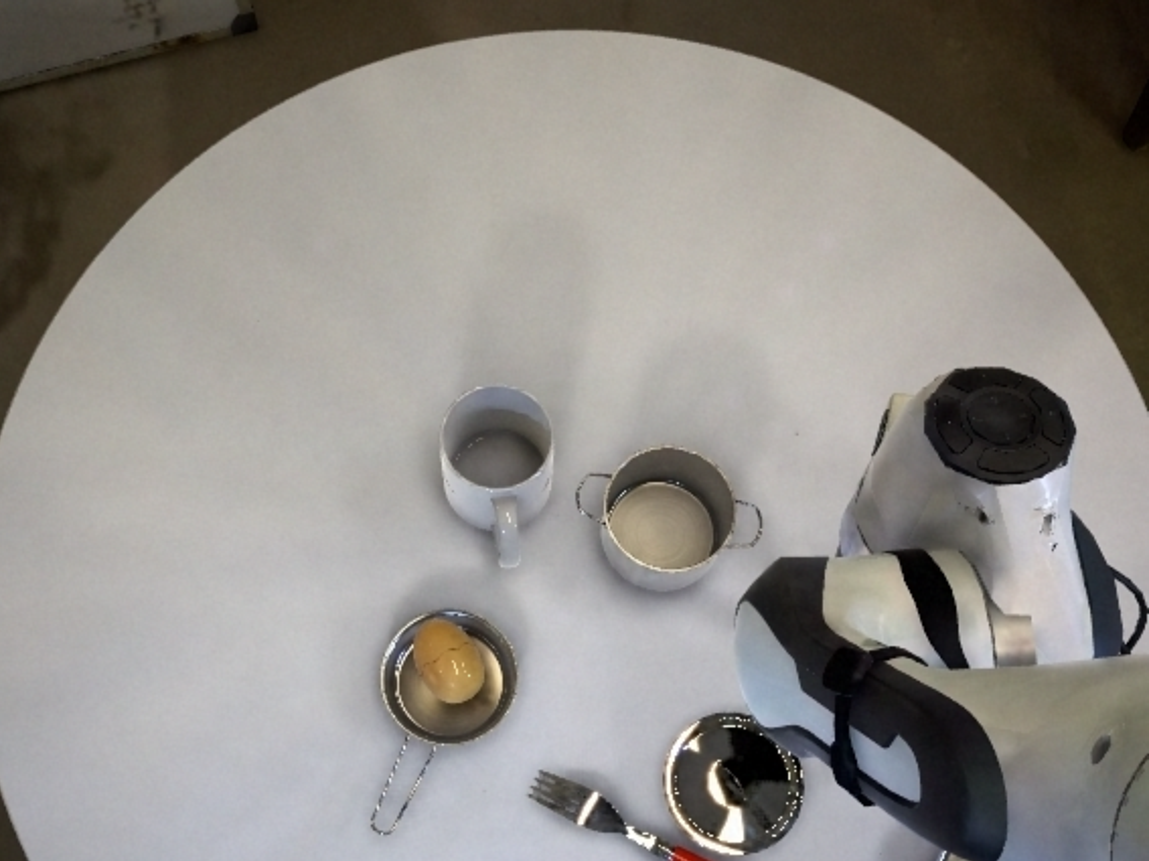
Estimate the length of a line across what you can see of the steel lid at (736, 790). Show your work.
True span ≈ 10.0 cm
Opposite edges: (676, 737), (784, 834)
Apparent span = √((784 - 676)² + (834 - 737)²) = 145 px
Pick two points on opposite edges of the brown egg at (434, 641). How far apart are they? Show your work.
True span ≈ 3.7 cm
Opposite edges: (413, 653), (459, 628)
Apparent span = √((459 - 413)² + (653 - 628)²) = 52 px
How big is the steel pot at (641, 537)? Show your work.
True span ≈ 10.5 cm
Opposite edges: (604, 549), (726, 478)
Apparent span = √((726 - 604)² + (549 - 478)²) = 141 px
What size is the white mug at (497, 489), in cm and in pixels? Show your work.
True span ≈ 13.0 cm
Opposite edges: (497, 383), (497, 553)
Apparent span = 553 - 383 = 170 px
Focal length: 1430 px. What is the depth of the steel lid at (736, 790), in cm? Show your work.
Depth = focal length × true span / apparent span = 1430 × 10.0 / 145 = 98.6 cm
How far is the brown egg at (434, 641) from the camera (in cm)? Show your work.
Depth = focal length × true span / apparent span = 1430 × 3.7 / 52 = 101.8 cm
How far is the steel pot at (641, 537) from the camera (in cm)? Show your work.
Depth = focal length × true span / apparent span = 1430 × 10.5 / 141 = 106.5 cm
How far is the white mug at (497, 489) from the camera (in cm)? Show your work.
Depth = focal length × true span / apparent span = 1430 × 13.0 / 170 = 109.4 cm
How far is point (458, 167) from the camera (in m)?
1.182
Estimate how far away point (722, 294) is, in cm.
114.4
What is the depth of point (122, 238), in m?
1.163
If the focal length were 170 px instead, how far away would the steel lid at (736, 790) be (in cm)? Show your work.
Depth = focal length × true span / apparent span = 170 × 10.0 / 145 = 11.7 cm
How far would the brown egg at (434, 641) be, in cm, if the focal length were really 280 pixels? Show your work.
Depth = focal length × true span / apparent span = 280 × 3.7 / 52 = 19.9 cm
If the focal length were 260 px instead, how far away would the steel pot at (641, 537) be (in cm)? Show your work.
Depth = focal length × true span / apparent span = 260 × 10.5 / 141 = 19.4 cm
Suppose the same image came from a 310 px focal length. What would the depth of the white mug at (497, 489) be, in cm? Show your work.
Depth = focal length × true span / apparent span = 310 × 13.0 / 170 = 23.7 cm
